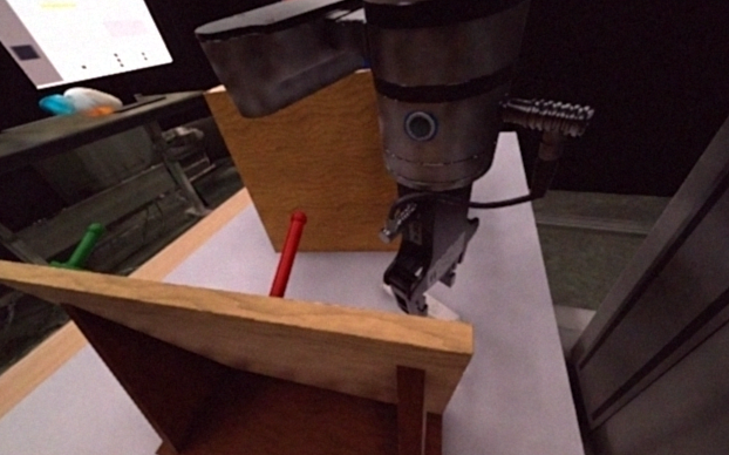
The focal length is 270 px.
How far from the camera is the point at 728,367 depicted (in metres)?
0.222

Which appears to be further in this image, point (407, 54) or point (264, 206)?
point (264, 206)

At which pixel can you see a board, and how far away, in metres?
(298, 435), 0.203 metres

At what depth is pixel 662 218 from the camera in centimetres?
31.8

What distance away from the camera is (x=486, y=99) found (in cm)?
10.2

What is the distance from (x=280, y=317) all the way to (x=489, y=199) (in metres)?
0.434

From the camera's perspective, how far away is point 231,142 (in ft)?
0.998

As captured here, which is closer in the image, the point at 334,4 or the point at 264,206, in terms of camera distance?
the point at 334,4

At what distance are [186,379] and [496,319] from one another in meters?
0.283

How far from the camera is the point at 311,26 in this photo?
126 mm

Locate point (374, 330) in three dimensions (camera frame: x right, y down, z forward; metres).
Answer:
(0.003, 0.029, 0.074)

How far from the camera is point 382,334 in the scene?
73 mm

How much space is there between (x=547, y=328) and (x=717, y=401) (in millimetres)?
141

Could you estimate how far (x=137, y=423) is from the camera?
0.235 metres

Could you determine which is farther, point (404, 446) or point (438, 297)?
point (438, 297)

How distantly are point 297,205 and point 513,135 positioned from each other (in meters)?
0.553

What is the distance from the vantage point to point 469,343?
0.223 ft

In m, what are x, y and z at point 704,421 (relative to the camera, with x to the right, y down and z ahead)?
(0.313, 0.179, 0.245)
